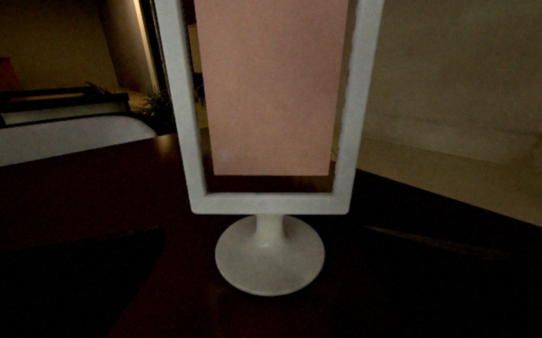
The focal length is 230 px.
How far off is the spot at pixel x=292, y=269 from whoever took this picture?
0.163 m

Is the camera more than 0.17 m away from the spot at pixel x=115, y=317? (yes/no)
no

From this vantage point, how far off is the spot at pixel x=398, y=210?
0.237 m

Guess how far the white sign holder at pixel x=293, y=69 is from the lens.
0.132 m

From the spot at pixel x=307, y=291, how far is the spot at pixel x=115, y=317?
0.115 m

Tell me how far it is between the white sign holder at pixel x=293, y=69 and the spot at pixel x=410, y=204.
0.204 m

